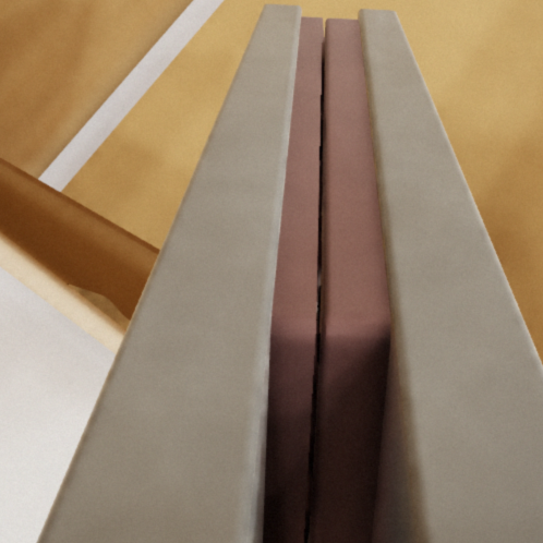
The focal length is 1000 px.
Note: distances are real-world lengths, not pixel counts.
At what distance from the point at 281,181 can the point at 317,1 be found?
0.13m

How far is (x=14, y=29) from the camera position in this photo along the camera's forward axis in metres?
0.13

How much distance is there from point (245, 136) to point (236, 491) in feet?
0.10

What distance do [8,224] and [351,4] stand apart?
8.0 cm

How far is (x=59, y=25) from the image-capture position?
143 millimetres

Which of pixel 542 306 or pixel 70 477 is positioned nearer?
pixel 70 477

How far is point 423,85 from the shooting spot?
7.1 cm

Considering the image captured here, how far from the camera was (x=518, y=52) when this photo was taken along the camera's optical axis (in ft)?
0.56

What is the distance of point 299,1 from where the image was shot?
0.17 meters

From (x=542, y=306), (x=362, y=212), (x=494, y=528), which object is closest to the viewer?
(x=494, y=528)

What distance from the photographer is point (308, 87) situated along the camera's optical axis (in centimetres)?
7.2

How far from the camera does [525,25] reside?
0.17m

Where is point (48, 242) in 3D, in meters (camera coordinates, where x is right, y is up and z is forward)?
(-0.026, 0.003, 0.121)

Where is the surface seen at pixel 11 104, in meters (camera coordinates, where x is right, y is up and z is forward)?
(-0.038, 0.024, 0.146)

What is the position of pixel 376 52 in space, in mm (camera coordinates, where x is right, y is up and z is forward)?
(8, 17, 78)

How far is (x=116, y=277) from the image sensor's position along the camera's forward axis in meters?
0.12

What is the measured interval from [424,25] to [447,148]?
120 mm

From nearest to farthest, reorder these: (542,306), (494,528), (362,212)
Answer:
(494,528) < (362,212) < (542,306)

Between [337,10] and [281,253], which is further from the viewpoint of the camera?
[337,10]

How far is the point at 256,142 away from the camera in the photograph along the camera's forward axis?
0.198 feet
